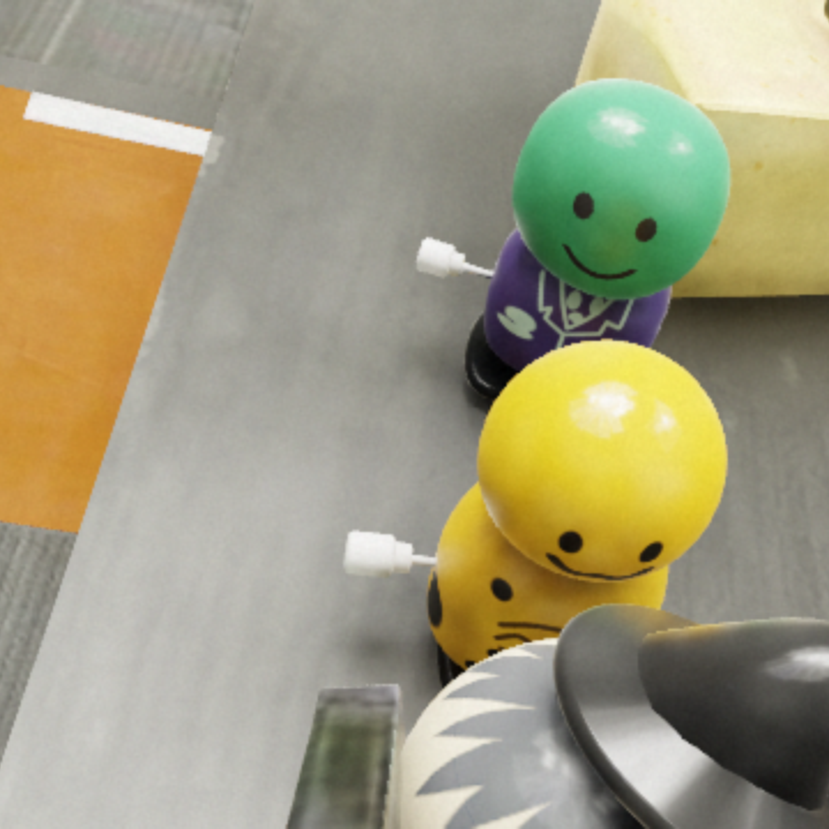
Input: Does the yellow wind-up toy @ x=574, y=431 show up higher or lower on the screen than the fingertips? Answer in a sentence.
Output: The yellow wind-up toy @ x=574, y=431 is higher in the image.
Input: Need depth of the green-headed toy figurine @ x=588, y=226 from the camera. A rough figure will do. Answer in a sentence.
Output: Measured from the camera, the green-headed toy figurine @ x=588, y=226 is 17 centimetres away.
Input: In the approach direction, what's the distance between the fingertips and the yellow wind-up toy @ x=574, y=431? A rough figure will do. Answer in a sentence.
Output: The remaining forward travel before the fingers are even with the yellow wind-up toy @ x=574, y=431 is 4 centimetres.
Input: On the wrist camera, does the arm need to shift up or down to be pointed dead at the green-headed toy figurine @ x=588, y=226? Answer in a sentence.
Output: In the wrist camera image, pointing straight at the green-headed toy figurine @ x=588, y=226 requires the gripper to move up.
